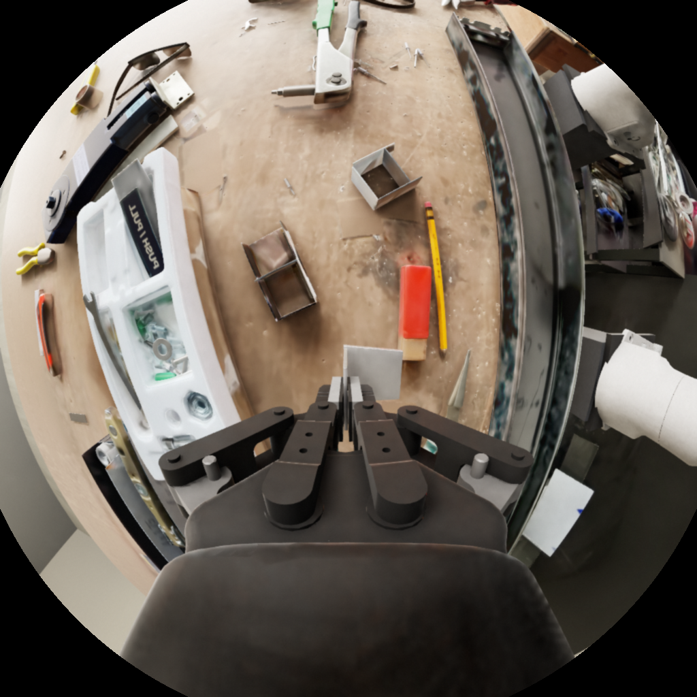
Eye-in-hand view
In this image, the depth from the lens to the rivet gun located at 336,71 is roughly 17.7 cm.
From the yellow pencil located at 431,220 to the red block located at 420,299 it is 8.7 cm.
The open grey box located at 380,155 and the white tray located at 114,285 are 28.8 cm apart.
